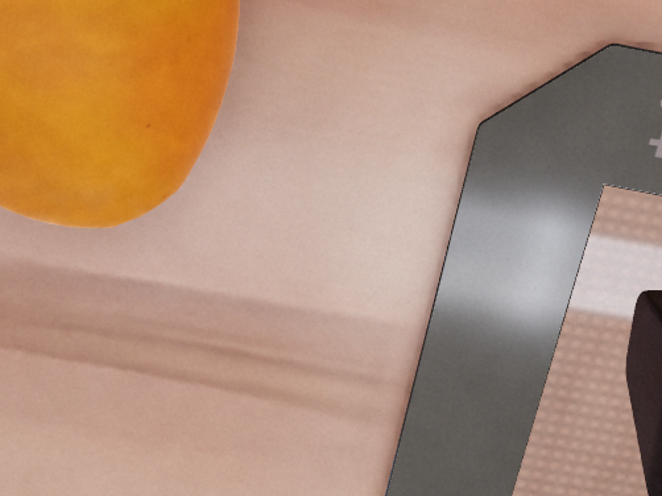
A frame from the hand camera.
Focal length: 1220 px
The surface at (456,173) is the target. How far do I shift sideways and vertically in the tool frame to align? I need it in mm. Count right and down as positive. (36, 25)
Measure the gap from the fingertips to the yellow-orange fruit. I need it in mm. 54
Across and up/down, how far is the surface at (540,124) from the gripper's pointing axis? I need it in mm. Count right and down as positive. (49, 15)
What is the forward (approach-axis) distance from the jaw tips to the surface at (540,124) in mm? 93
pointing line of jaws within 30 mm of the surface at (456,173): No.
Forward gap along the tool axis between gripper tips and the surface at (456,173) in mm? 94
